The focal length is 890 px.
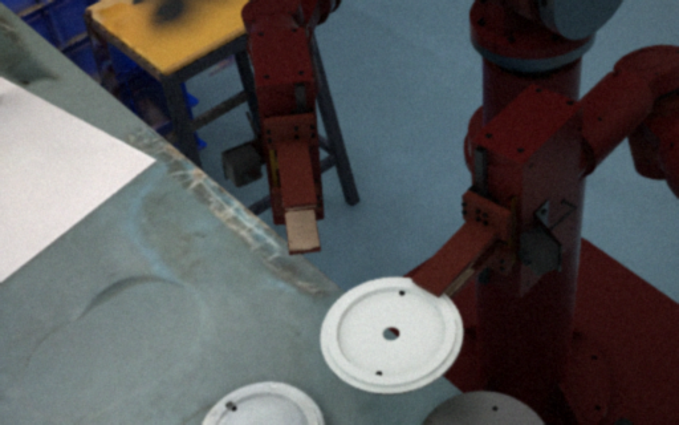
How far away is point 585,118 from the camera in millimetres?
675

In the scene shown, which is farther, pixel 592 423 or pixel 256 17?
pixel 592 423

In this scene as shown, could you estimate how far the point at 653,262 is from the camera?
1.760m

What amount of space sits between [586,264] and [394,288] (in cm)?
93.3

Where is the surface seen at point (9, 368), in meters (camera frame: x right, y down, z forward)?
(-0.267, 0.126, 0.725)

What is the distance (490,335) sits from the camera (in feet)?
3.869

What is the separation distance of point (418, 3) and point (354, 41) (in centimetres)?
23.9

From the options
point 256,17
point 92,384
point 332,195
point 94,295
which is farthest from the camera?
point 332,195

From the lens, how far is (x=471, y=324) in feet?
4.595

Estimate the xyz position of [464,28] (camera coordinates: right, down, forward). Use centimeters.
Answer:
(33.6, -49.3, 239.9)

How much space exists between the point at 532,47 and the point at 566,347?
0.509m

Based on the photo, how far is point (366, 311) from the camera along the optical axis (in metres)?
0.604

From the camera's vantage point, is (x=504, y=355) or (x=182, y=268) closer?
(x=182, y=268)

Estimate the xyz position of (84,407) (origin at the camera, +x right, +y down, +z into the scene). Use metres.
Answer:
(-0.197, 0.150, 0.689)

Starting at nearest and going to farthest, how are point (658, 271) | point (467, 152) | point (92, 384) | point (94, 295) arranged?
point (92, 384), point (94, 295), point (467, 152), point (658, 271)

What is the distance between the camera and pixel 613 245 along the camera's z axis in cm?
180.4

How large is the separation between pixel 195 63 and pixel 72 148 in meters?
0.653

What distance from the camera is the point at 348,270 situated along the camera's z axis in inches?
72.64

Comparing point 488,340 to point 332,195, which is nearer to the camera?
point 488,340

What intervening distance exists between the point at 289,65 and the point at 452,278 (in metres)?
0.201

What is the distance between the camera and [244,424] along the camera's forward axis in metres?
0.651

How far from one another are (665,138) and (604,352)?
729 millimetres

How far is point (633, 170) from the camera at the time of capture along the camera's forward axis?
1945mm
